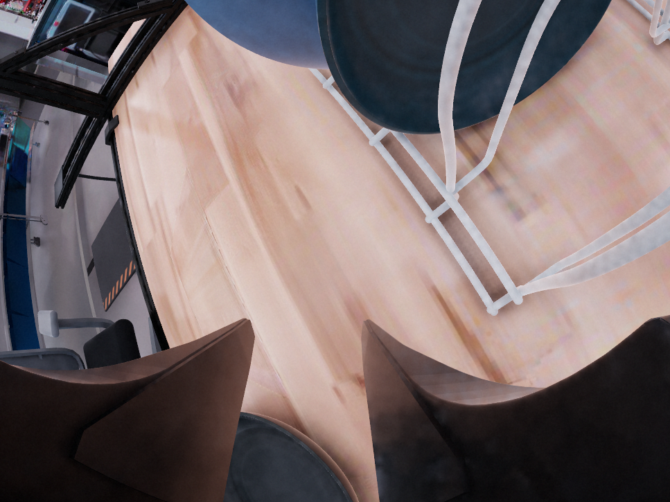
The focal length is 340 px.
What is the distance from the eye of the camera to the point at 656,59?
0.138 m

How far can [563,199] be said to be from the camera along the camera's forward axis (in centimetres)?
18.0

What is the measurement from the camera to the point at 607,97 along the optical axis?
16.2cm

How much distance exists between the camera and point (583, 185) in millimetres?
174

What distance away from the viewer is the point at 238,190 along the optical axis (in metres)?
0.309

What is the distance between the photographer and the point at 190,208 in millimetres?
344

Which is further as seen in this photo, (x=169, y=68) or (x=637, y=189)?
(x=169, y=68)

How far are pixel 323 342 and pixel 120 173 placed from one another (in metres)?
0.413

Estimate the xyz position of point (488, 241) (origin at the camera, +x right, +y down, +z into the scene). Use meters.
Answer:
(0.098, -0.006, 0.204)

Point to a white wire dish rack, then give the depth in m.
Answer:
[574,275], 0.082 m

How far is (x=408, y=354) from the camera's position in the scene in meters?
0.074

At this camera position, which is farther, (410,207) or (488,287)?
(410,207)

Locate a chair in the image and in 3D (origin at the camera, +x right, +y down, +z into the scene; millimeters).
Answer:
(110, 342), at (-836, 338, 1054)

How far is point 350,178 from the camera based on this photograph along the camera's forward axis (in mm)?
253

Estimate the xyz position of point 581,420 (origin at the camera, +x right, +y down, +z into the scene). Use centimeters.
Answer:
(1.5, 1.0, 1.6)

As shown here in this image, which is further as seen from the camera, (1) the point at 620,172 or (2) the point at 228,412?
(1) the point at 620,172

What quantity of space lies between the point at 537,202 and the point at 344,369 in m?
0.181

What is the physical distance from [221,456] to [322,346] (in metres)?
0.178

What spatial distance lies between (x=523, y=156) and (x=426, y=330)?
0.133 meters
